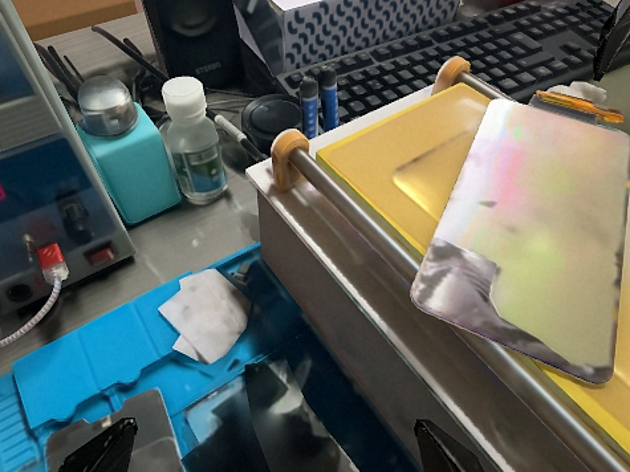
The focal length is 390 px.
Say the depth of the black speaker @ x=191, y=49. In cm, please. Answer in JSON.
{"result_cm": 41.2}
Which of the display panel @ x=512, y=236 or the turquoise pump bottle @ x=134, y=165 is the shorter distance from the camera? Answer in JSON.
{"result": "display panel"}
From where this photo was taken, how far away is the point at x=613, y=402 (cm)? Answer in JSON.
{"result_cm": 14.2}
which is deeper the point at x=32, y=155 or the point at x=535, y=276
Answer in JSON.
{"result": "point at x=32, y=155"}
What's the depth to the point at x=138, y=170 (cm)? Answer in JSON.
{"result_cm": 29.0}
